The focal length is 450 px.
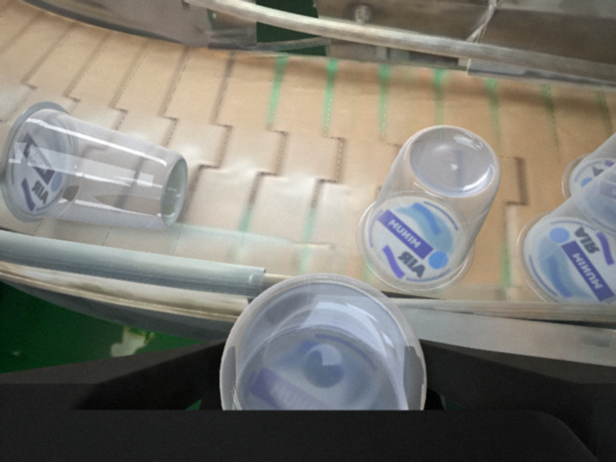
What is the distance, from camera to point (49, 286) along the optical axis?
0.248m

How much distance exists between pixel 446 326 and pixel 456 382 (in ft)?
0.446

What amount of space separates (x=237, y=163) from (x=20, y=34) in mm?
214

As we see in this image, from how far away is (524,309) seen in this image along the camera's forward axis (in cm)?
22.1

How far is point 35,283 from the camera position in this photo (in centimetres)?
24.9

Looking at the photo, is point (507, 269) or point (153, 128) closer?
point (507, 269)

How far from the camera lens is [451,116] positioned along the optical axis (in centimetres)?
30.8

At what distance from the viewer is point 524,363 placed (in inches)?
2.65

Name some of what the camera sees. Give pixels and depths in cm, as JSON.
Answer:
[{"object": "curved guide rail", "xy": [190, 297], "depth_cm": 22.7}, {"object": "clear plastic water cup", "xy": [119, 188], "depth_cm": 22.8}]

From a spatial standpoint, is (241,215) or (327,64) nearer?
(241,215)

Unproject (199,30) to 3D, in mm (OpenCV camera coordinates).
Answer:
(-80, -147, 329)

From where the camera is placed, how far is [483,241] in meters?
0.263

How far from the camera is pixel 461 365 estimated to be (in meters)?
0.082

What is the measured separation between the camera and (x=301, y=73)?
0.327 meters

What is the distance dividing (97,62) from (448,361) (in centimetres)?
34.0

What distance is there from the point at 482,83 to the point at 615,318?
182 millimetres

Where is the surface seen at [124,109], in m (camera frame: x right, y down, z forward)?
(-0.127, -0.084, 0.310)

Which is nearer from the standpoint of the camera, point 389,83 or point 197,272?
point 197,272
